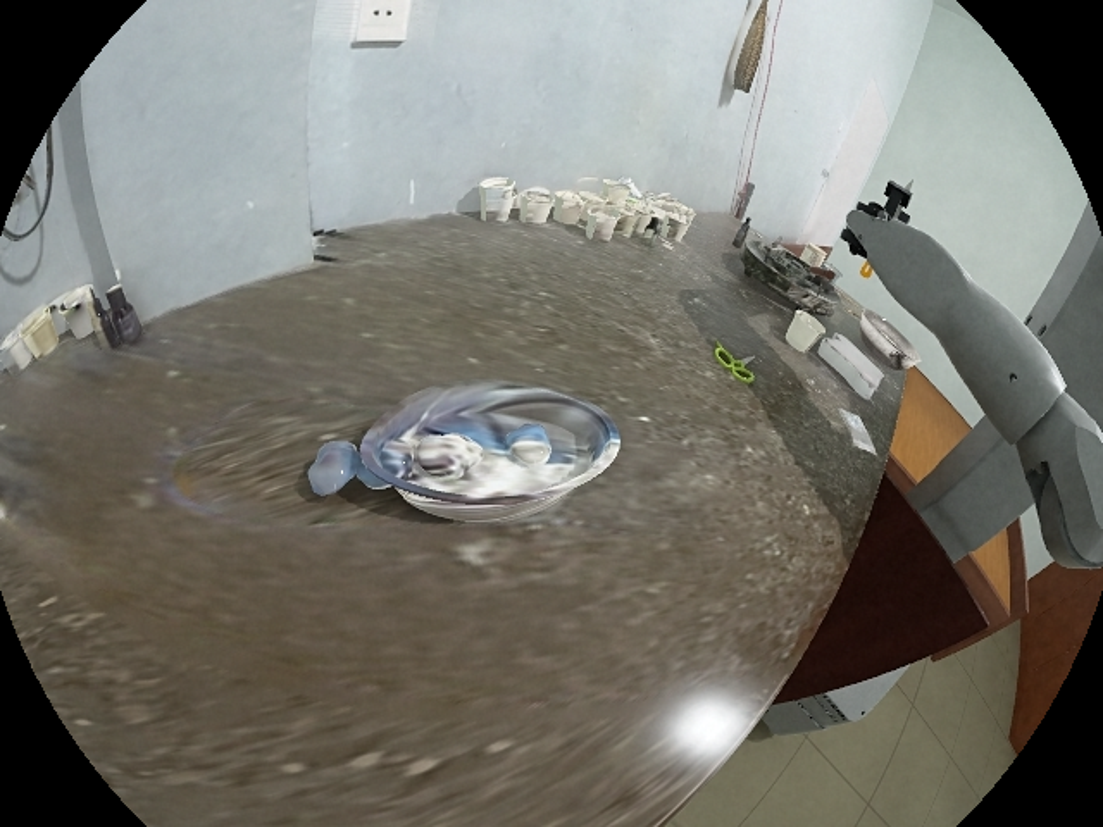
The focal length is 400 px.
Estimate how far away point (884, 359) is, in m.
0.632
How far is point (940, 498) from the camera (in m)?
0.483
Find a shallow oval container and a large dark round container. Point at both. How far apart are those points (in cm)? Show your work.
Shallow oval container: at (517, 440), depth ≈ 26.5 cm
Large dark round container: at (767, 257), depth ≈ 66.8 cm
Offset in the image plane ≈ 55.6 cm
Depth offset = 66.8 - 26.5 = 40.3 cm
Straight-line distance = √(offset in the image plane² + depth offset²) = √(55.6² + 40.3²) = 68.7 cm
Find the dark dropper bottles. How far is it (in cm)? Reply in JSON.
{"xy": [109, 340], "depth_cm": 24.8}
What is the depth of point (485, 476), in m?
0.254
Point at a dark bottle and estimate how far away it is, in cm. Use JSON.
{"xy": [123, 324], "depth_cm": 25.1}
